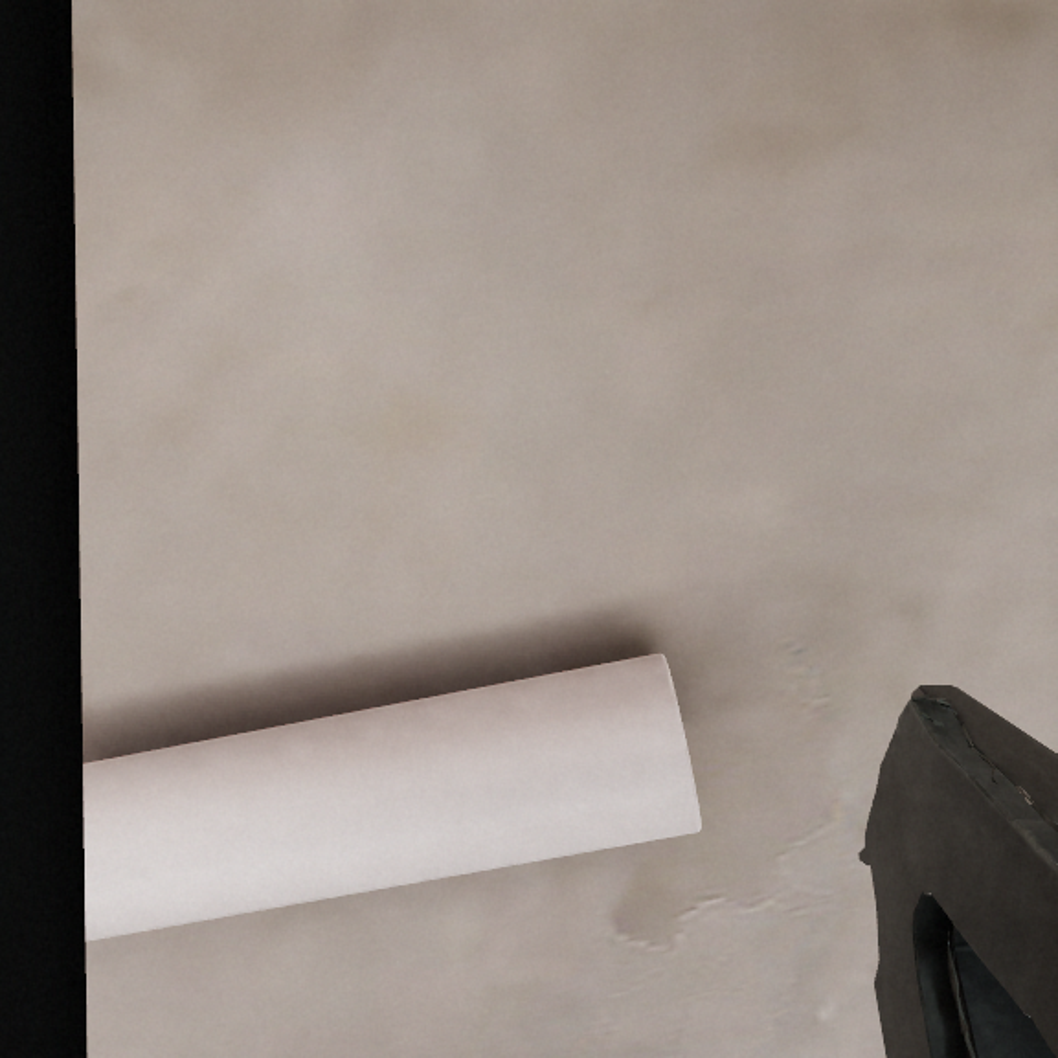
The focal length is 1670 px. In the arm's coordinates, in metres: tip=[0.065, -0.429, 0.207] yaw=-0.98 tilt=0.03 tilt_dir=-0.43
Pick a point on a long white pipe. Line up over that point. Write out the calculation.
Long white pipe: pixel (324, 814)
Spot straight below the gripper: (367, 13)
Offset right in the picture ≈ -0.008 m
Offset up in the picture ≈ -0.126 m
Picture right, in the arm's axes = (cos(yaw), sin(yaw)) = (cos(-0.98), sin(-0.98)) = (0.557, -0.830)
Picture up, in the arm's axes = (-sin(yaw), cos(yaw)) = (0.830, 0.557)
Move = offset right * picture right + offset up * picture up = -0.008 * (0.557, -0.830) + (-0.126) * (0.830, 0.557) = (-0.109, -0.064) m
Target = tip + move = (0.065, -0.429) + (-0.109, -0.064) = (-0.044, -0.493) m
Length of the move = sqrt((-0.109)^2 + (-0.064)^2) = 0.126 m
Lined up to begin with (within 0.02 m)? 0.126 >= 0.02, so no
